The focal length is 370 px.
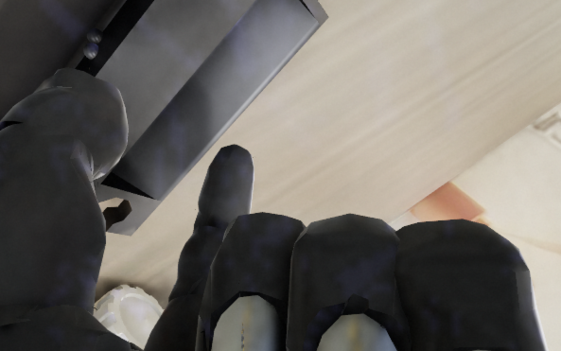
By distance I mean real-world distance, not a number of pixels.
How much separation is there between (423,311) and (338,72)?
18.1cm

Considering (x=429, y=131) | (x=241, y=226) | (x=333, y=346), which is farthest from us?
(x=429, y=131)

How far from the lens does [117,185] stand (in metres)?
0.151

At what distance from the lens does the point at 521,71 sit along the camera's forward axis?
34.5 centimetres

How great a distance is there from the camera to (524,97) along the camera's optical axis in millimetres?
396

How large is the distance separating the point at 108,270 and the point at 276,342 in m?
0.199

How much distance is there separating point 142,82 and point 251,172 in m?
0.047

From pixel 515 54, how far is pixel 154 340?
0.348 metres

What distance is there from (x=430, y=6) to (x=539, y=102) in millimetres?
307

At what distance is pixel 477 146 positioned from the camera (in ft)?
1.379

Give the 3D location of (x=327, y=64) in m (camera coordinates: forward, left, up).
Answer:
(0.202, -0.026, 0.060)

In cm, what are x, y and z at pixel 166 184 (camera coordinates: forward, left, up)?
(16.3, 5.0, -0.4)

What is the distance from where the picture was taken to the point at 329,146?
0.845 feet

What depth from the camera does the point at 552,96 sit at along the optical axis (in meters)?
0.440

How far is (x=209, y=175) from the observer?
12.8cm

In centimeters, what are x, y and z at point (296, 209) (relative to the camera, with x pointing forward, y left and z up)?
(29.4, -1.3, -2.7)

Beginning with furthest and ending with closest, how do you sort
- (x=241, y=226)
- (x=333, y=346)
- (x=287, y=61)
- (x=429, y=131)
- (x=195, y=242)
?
(x=429, y=131) → (x=287, y=61) → (x=195, y=242) → (x=241, y=226) → (x=333, y=346)

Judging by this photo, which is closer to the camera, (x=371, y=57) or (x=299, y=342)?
(x=299, y=342)

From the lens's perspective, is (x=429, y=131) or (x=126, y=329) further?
(x=429, y=131)

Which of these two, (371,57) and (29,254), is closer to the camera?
(29,254)

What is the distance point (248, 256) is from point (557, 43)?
0.410 meters

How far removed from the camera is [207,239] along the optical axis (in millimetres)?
121

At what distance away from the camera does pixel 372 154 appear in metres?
0.299
